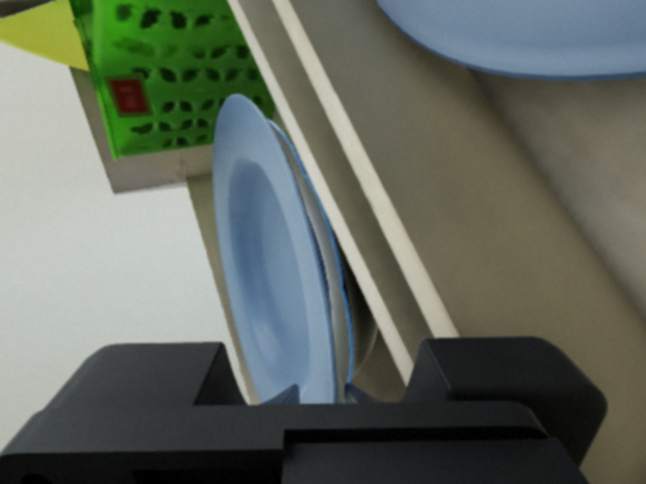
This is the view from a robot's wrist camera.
Work out how far the spot at <546, 104> is from the camera's viewpoint.

roughly 0.117m

Work out how far the spot at <614, 253> is from the camera's viewpoint.

roughly 0.110m

Work out how far the spot at <237, 114> is from the camera's viewpoint.

roughly 0.206m

Work out how far the spot at <463, 320> is from the camera's viewpoint.

roughly 0.081m

Work out how far the spot at <470, 189> is from the camera's viewpoint.

roughly 0.104m

